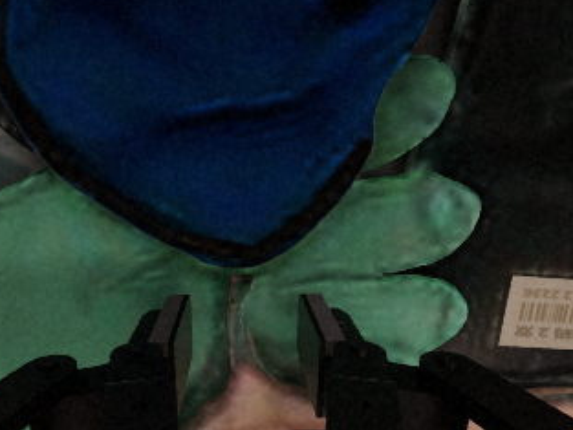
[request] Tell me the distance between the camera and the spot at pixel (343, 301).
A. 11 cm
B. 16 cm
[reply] B.
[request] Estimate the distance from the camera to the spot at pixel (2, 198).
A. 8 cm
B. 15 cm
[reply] B.
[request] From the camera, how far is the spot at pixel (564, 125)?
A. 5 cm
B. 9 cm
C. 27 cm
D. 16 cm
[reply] D.
